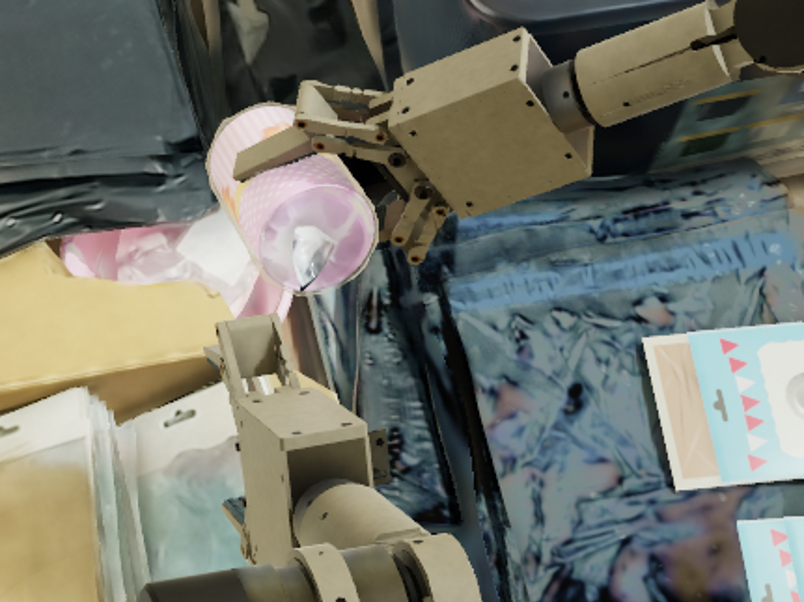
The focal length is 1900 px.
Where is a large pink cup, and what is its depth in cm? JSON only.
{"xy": [331, 220], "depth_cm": 107.4}
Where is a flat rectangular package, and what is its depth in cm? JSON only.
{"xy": [32, 524], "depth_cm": 133.7}
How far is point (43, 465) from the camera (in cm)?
135.1
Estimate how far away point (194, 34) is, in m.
1.60
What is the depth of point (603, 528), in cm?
142.1
